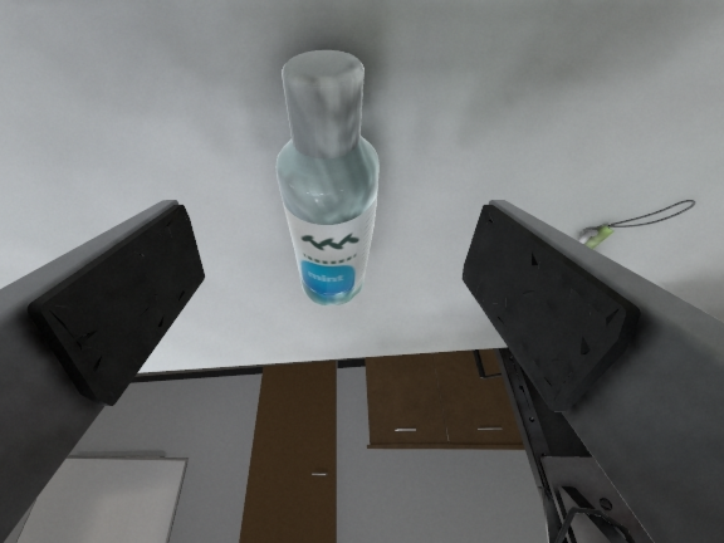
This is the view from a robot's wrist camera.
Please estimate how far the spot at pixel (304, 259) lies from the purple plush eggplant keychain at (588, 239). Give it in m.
0.174 m

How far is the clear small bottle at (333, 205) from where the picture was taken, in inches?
4.0 in

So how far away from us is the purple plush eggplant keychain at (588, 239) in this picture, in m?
0.188 m

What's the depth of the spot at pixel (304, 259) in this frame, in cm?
13.5 cm

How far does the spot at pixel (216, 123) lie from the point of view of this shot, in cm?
11.0 cm

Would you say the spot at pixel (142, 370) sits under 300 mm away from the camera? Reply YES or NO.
NO

